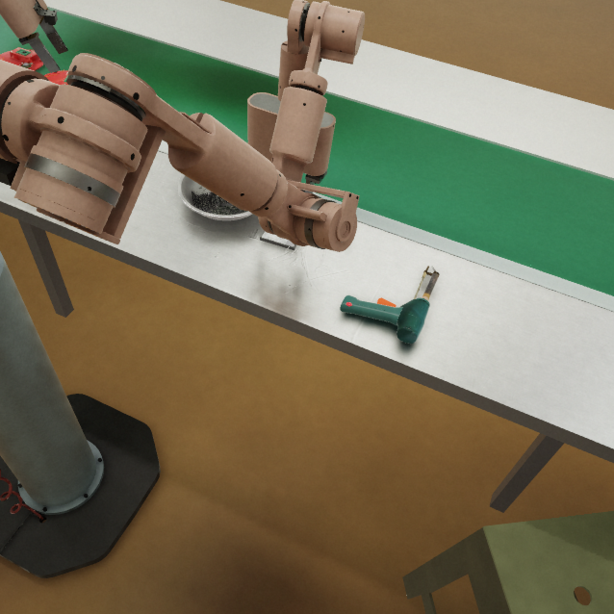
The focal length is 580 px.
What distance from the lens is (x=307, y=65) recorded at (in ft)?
2.721

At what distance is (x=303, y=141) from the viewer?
83.9cm

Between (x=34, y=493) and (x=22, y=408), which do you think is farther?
(x=34, y=493)

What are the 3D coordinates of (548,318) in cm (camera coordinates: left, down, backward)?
(-44.1, 2.0, -106.4)

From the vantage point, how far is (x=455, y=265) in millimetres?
1137

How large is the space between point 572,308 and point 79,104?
91.4 cm

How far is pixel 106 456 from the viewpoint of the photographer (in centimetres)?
157.0

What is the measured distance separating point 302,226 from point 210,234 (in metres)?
0.384

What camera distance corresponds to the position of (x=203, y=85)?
4.944ft

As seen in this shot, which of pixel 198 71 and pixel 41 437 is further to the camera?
pixel 198 71

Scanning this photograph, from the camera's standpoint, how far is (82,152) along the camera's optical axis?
20.86 inches

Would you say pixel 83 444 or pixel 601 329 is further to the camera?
pixel 83 444

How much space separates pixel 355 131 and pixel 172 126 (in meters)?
0.895

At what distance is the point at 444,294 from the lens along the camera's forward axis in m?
1.083

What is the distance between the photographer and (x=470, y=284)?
1.106 m

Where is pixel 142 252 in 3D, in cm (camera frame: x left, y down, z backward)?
(31.0, -10.3, -109.9)

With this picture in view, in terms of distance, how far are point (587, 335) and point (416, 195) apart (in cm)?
45.7
